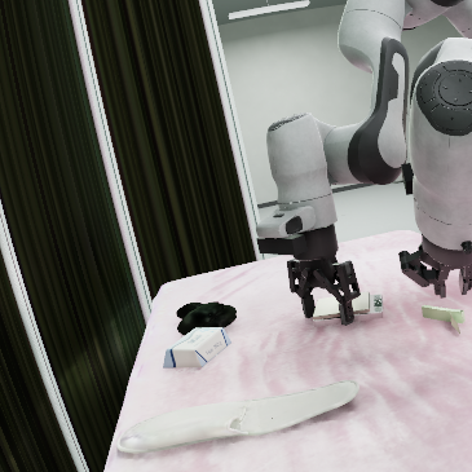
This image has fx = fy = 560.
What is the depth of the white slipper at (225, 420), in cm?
65.8
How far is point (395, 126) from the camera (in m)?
0.792
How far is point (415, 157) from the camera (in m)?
0.444
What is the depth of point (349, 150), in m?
0.800
